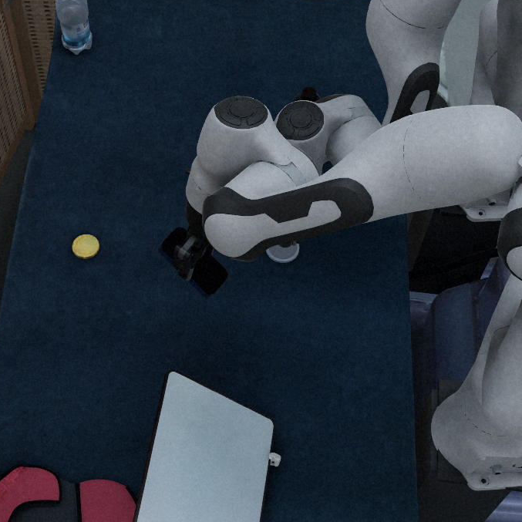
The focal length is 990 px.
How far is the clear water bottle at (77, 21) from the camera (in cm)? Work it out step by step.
Actual size ≈ 5.6 cm
Edges: (60, 24), (88, 20)
Size in pixels = √((88 - 60)² + (24 - 20)²) = 28 px
Depth = focal length · actual size / size in pixels = 990 · 5.6 / 28 = 198.0 cm
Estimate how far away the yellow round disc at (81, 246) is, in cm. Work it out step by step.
Actual size ≈ 4.9 cm
Edges: (71, 246), (99, 246)
Size in pixels = 99 - 71 = 28 px
Depth = focal length · actual size / size in pixels = 990 · 4.9 / 28 = 173.2 cm
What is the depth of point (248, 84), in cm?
198.2
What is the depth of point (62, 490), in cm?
155.1
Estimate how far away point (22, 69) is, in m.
2.62
